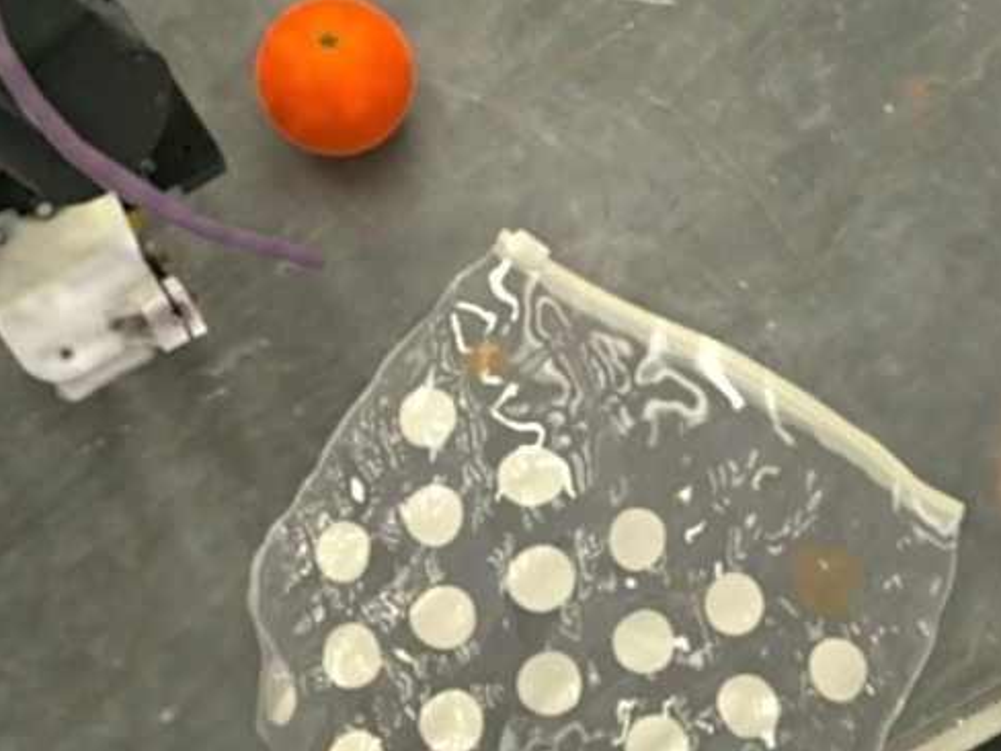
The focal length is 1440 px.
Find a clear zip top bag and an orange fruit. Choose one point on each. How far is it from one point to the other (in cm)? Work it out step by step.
Clear zip top bag: at (583, 698), depth ~ 62.8 cm
Orange fruit: at (357, 54), depth ~ 67.5 cm
Gap across the image ~ 31.0 cm
Depth gap = 67.5 - 62.8 = 4.7 cm
Straight-line distance = sqrt(gap across the image**2 + depth gap**2) = sqrt(31.0**2 + 4.7**2) = 31.4 cm
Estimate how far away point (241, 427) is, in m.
0.692
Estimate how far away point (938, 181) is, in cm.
73.2
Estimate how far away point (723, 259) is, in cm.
71.9
